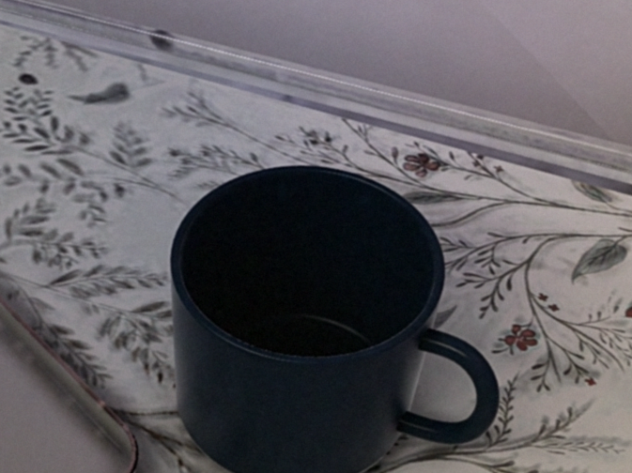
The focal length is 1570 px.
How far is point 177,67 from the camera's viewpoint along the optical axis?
0.785 m

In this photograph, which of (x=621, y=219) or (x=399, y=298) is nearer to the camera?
(x=399, y=298)

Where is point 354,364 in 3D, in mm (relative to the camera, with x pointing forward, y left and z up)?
(529, -13, -43)

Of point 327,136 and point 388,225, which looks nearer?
point 388,225

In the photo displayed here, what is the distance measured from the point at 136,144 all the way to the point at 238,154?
1.83 inches

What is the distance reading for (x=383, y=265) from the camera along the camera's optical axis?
60.5cm

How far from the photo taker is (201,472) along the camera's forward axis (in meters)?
0.588

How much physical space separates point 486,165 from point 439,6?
7.8 cm

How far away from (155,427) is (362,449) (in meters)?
0.084

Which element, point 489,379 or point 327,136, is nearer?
point 489,379

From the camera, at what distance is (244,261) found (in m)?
0.613

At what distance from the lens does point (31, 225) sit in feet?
2.209

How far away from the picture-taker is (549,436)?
2.007 ft

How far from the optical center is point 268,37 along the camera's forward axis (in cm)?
77.4

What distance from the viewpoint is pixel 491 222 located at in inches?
27.37

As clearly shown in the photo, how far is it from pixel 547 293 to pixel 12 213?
23.2 centimetres

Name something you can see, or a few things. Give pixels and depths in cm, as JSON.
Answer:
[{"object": "dark blue mug", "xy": [282, 283], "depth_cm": 62.9}]

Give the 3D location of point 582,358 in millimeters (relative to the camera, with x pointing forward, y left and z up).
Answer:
(642, -109, -50)
